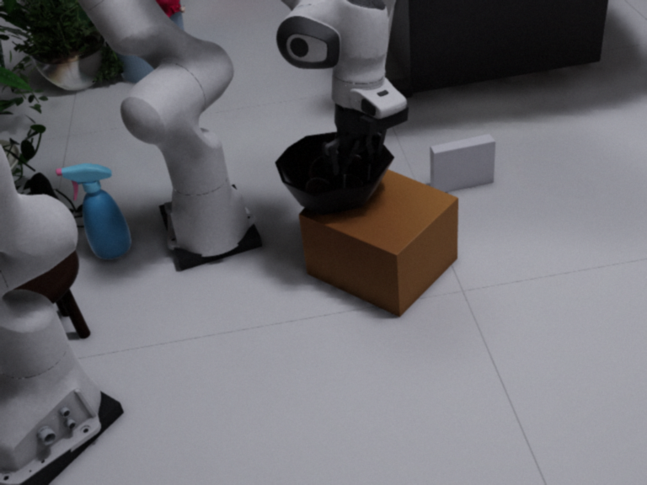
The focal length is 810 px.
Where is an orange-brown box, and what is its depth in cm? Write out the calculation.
Position in the image: (369, 244)
Edge pixels: (351, 294), (406, 176)
Span in the image = sqrt((406 - 351)^2 + (294 - 176)^2) = 130 px
Real span: about 24.6 cm
Distance from the camera = focal length * real span / span in the image = 810 * 24.6 / 130 = 153.3 cm
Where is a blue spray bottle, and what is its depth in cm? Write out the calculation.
Position in the image: (98, 210)
Edge pixels: (85, 231), (124, 217)
Span in the image = sqrt((124 - 85)^2 + (231 - 217)^2) = 41 px
Real span: about 8.2 cm
Distance from the camera = focal length * real span / span in the image = 810 * 8.2 / 41 = 162.0 cm
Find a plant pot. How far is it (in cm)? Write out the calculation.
Position in the image: (77, 79)
Edge pixels: (44, 76), (102, 54)
Span in the image = sqrt((102 - 44)^2 + (76 - 54)^2) = 62 px
Real span: about 16.7 cm
Distance from the camera = focal length * real span / span in the image = 810 * 16.7 / 62 = 218.2 cm
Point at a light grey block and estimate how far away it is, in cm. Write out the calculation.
Position in the image: (477, 170)
Edge pixels: (430, 170), (494, 157)
Span in the image = sqrt((494 - 430)^2 + (170 - 157)^2) = 65 px
Real span: about 13.6 cm
Distance from the camera = focal length * real span / span in the image = 810 * 13.6 / 65 = 169.5 cm
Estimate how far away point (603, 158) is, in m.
1.776
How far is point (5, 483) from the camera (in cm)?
123.0
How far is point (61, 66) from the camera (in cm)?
215.8
